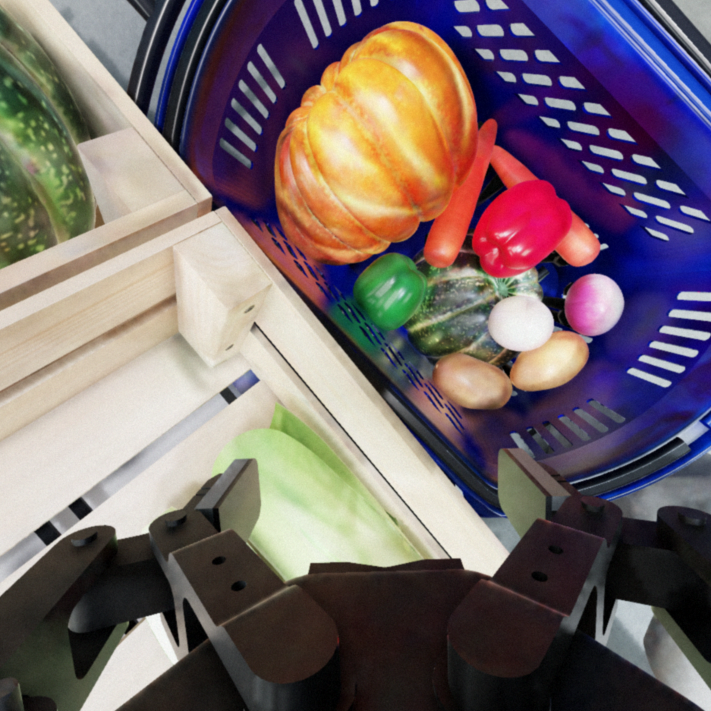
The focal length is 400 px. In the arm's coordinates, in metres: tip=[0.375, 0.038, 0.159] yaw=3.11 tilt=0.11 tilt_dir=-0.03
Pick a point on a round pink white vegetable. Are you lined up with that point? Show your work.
Round pink white vegetable: at (590, 308)
Going straight down, the gripper lands at: (386, 421)
Gap right in the picture ≈ 0.194 m
Gap up in the picture ≈ 0.045 m
Picture right, in the arm's axes = (cos(yaw), sin(yaw)) = (cos(3.11), sin(3.11)) = (-1.000, 0.032)
Picture up, in the arm's axes = (-sin(yaw), cos(yaw)) = (-0.032, -1.000)
Move = gap right × picture right + gap up × picture up = 0.194 × (-1.000, 0.032) + 0.045 × (-0.032, -1.000) = (-0.195, -0.039) m
New position = tip + move = (0.375, 0.038) + (-0.195, -0.039) = (0.180, -0.001) m
Distance to move = √((-0.195)² + (-0.039)²) = 0.199 m
Lined up (within 0.02 m)? 0.199 ≥ 0.02, so no
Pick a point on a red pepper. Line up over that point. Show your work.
Red pepper: at (503, 253)
Going straight down, the gripper lands at: (386, 421)
Gap right in the picture ≈ 0.105 m
Gap up in the picture ≈ 0.102 m
Picture right, in the arm's axes = (cos(yaw), sin(yaw)) = (cos(3.11), sin(3.11)) = (-1.000, 0.032)
Picture up, in the arm's axes = (-sin(yaw), cos(yaw)) = (-0.032, -1.000)
Move = gap right × picture right + gap up × picture up = 0.105 × (-1.000, 0.032) + 0.102 × (-0.032, -1.000) = (-0.108, -0.099) m
New position = tip + move = (0.375, 0.038) + (-0.108, -0.099) = (0.267, -0.061) m
Distance to move = √((-0.108)² + (-0.099)²) = 0.147 m
Lined up already (within 0.02 m)? 0.147 ≥ 0.02, so no
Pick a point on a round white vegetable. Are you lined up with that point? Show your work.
Round white vegetable: at (526, 329)
Going straight down, the gripper lands at: (386, 421)
Gap right in the picture ≈ 0.127 m
Gap up in the picture ≈ 0.027 m
Picture right, in the arm's axes = (cos(yaw), sin(yaw)) = (cos(3.11), sin(3.11)) = (-1.000, 0.032)
Picture up, in the arm's axes = (-sin(yaw), cos(yaw)) = (-0.032, -1.000)
Move = gap right × picture right + gap up × picture up = 0.127 × (-1.000, 0.032) + 0.027 × (-0.032, -1.000) = (-0.128, -0.023) m
New position = tip + move = (0.375, 0.038) + (-0.128, -0.023) = (0.247, 0.015) m
Distance to move = √((-0.128)² + (-0.023)²) = 0.130 m
Lined up (within 0.02 m)? 0.130 ≥ 0.02, so no
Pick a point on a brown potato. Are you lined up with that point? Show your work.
Brown potato: at (541, 375)
Going straight down, the gripper lands at: (386, 421)
Gap right in the picture ≈ 0.145 m
Gap up in the picture ≈ -0.020 m, ignoring height (the point only appears above the landing spot because of the viewpoint)
Picture right, in the arm's axes = (cos(yaw), sin(yaw)) = (cos(3.11), sin(3.11)) = (-1.000, 0.032)
Picture up, in the arm's axes = (-sin(yaw), cos(yaw)) = (-0.032, -1.000)
Move = gap right × picture right + gap up × picture up = 0.145 × (-1.000, 0.032) + (-0.020) × (-0.032, -1.000) = (-0.144, 0.025) m
New position = tip + move = (0.375, 0.038) + (-0.144, 0.025) = (0.231, 0.063) m
Distance to move = √((-0.144)² + 0.025²) = 0.146 m
Lined up (within 0.02 m)? 0.146 ≥ 0.02, so no
